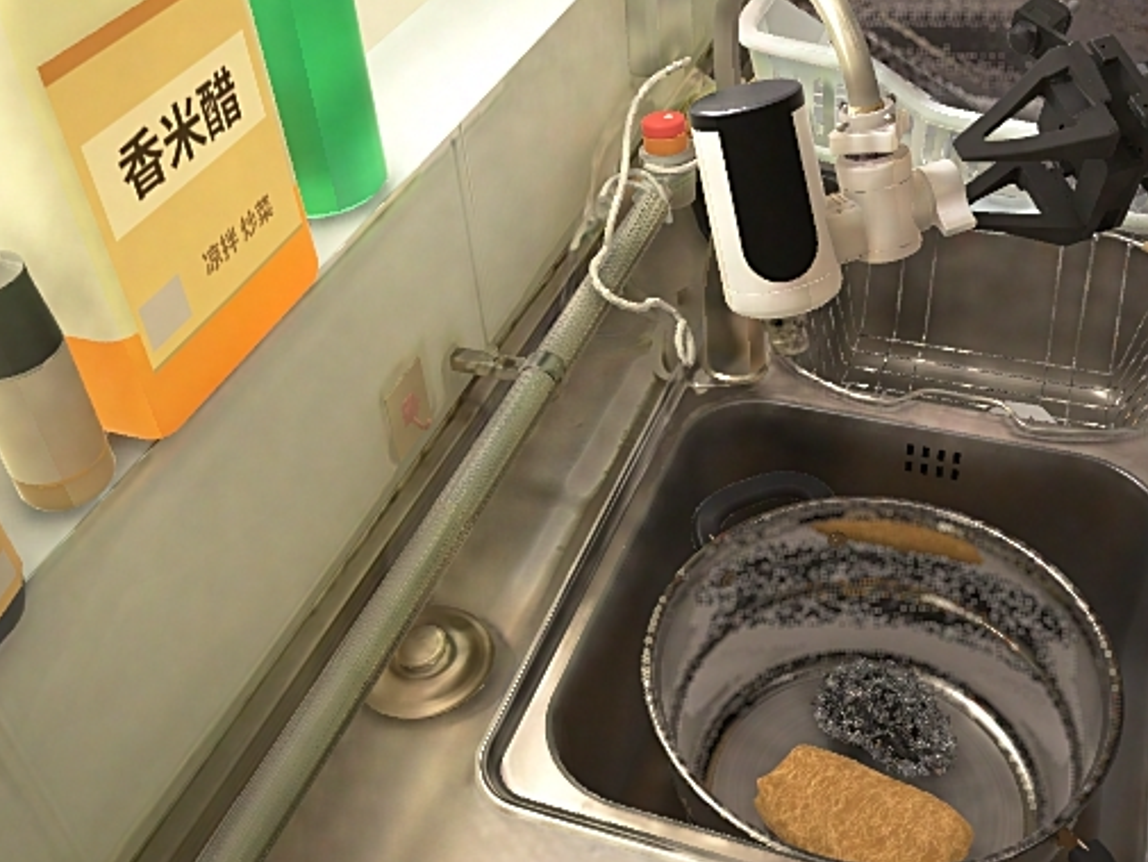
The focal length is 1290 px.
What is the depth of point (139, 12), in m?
0.528
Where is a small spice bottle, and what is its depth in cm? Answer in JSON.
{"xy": [62, 440], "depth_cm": 54.3}
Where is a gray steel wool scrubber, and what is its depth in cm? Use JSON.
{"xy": [860, 701], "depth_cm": 92.8}
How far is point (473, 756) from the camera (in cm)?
72.3
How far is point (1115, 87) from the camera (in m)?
0.705
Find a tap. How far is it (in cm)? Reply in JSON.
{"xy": [739, 158], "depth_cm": 67.7}
